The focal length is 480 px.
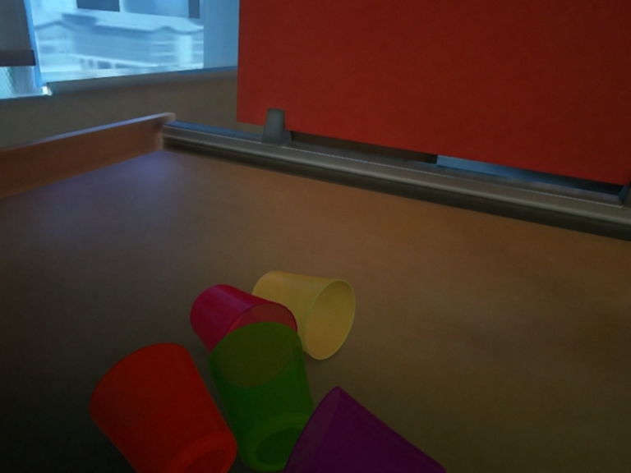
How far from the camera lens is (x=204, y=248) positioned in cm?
62.4

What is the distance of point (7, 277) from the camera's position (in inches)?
20.53

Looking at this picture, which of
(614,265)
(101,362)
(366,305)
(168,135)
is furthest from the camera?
(168,135)

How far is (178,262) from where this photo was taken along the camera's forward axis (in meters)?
0.583

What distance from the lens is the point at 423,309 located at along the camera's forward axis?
529 millimetres

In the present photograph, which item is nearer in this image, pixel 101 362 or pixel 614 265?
pixel 101 362

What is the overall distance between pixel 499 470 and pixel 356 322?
0.195 m

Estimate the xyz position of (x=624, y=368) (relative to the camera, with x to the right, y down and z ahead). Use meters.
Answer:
(0.297, 0.127, 0.460)

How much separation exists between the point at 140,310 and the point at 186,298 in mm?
49

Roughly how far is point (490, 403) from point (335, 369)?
0.438 ft

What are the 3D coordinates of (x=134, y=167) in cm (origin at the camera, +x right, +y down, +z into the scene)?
(-34.9, -13.4, 91.9)

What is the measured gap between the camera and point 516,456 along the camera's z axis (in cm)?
35.2

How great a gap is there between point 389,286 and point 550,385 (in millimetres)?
203

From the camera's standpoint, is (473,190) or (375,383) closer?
(375,383)

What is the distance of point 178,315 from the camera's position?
0.481 metres

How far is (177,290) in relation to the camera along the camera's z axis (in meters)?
0.525

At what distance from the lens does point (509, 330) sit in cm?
50.4
